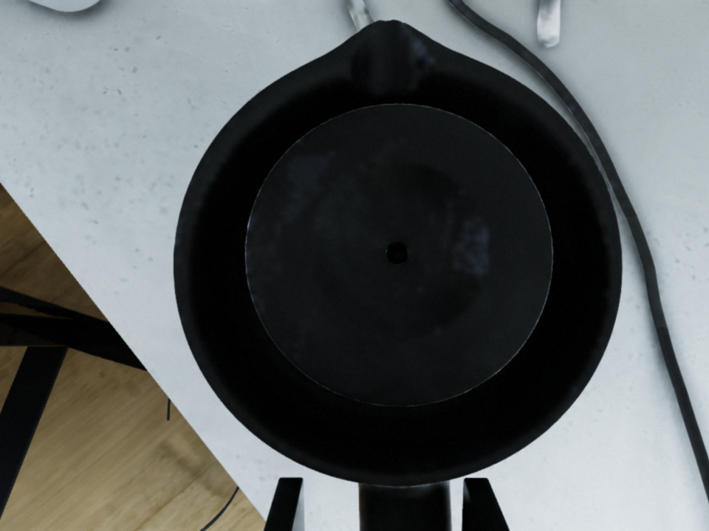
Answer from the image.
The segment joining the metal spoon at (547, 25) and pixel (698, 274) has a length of 7.5 inches.
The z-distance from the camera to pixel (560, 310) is 6.6 inches.
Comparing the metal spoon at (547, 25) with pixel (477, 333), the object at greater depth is the metal spoon at (547, 25).
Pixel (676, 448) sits 12.0 inches from the camera.
